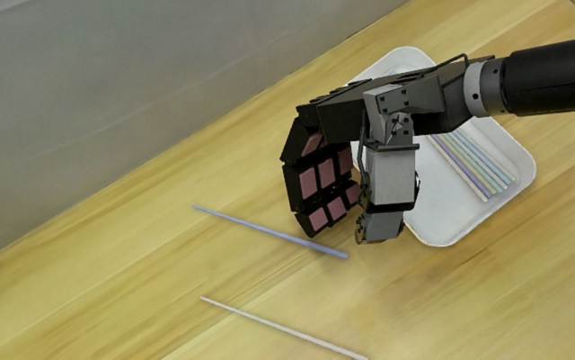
**Question:** Say the depth of the light blue chopstick at pixel column 506, row 180. Tell me briefly.
**Answer:** 69.3 cm or so.

**Question:** Say whether the periwinkle chopstick at pixel column 265, row 229 is located less than 100 cm from the camera that shot this. True or false?
**Answer:** true

**Question:** I'm wondering how far pixel column 85, row 355 is from the periwinkle chopstick at pixel column 265, row 229. Tell me briefly.
**Answer:** 31.3 cm

**Question:** Where along the depth axis is pixel column 85, row 355, counting from the camera? Answer in a sentence.
**Answer:** The camera is 69.2 cm from pixel column 85, row 355.

